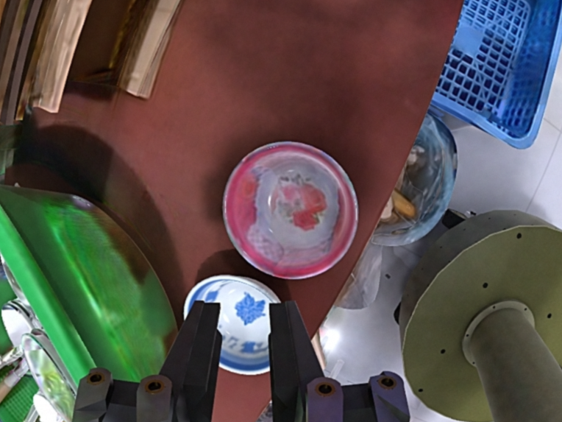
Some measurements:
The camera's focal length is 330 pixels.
- Figure out whether the point at [477, 364] or the pink rimmed bowl at [303, 235] is nearer the camera. Tell me briefly.
- The pink rimmed bowl at [303, 235] is closer to the camera.
- From the camera's viewpoint, is the point at [32, 261] closer in than the point at [553, 373]?
- Yep.
- How much farther from the camera is the point at [143, 286] than the point at [6, 255]? [inches] Roughly is fine. Tell me briefly.
- About 4 inches further away.
- What distance is the point at [176, 364] from the camera at? [inches] Roughly is fine. Tell me briefly.
- Around 4 inches.
